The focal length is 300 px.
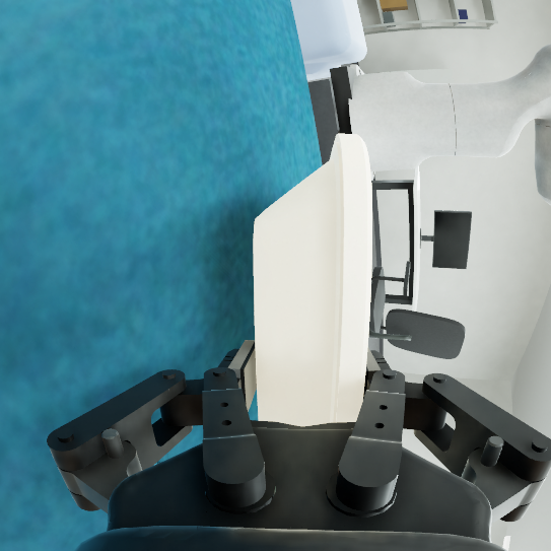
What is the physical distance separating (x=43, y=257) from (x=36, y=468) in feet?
0.275

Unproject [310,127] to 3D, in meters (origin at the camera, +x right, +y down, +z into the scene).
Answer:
(0.034, -0.151, 0.284)

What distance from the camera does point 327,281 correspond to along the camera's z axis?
110 millimetres

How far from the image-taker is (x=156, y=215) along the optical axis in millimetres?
134

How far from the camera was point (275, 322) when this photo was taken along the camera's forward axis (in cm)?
12.5

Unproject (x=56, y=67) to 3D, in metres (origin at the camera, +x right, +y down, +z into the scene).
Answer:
(-0.084, -0.077, 0.075)

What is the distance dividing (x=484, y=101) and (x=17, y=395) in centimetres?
48.6

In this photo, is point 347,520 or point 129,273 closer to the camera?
point 347,520

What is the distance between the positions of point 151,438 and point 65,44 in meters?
0.149

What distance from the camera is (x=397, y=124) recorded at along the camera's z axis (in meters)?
0.340

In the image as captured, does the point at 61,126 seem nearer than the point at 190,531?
No

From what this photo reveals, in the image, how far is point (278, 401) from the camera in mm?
130

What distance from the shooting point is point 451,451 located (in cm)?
7.5

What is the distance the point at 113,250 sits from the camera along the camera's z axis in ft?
0.376

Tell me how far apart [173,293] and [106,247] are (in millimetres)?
45

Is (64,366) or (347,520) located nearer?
(347,520)

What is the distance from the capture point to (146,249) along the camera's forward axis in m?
0.131
